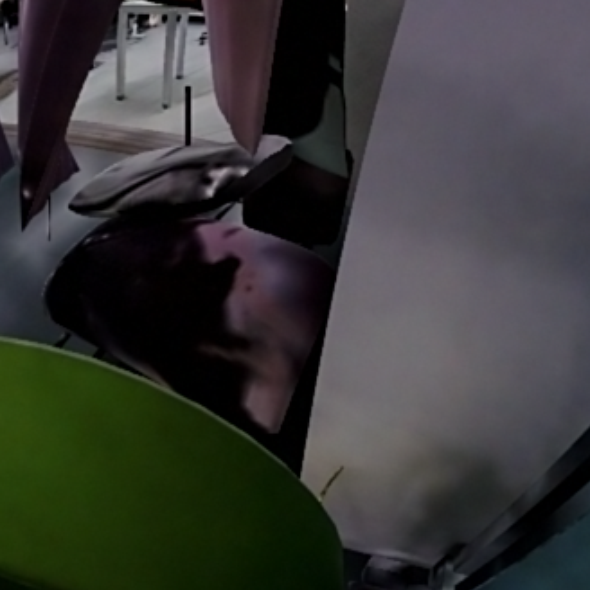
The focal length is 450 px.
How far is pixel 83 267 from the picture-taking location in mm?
792

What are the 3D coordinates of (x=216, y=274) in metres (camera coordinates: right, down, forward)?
(-0.133, -0.036, 0.761)

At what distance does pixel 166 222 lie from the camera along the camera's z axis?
2.820ft

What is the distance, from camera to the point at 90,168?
66.11 inches

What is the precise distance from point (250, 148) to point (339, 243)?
82.2cm

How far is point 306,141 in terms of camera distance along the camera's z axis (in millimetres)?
964

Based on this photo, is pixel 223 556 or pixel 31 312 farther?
pixel 31 312

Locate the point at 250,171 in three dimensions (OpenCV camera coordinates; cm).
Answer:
(-9.5, -24.7, 89.6)

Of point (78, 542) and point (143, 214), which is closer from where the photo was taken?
point (78, 542)

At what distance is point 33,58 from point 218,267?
45.2 centimetres

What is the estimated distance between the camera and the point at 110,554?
0.03 metres

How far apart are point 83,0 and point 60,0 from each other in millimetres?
52

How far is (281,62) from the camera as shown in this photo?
35.32 inches

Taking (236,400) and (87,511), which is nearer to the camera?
(87,511)

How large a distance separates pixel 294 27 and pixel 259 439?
85.4 cm

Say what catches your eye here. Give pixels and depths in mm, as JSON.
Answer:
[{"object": "yellow-green bag", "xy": [143, 522], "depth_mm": 35}, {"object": "light grey bag", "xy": [178, 173], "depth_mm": 874}, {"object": "dark maroon bag", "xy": [177, 310], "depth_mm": 714}]

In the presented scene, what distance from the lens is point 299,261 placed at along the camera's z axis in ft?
2.63

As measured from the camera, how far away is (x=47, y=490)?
0.03m
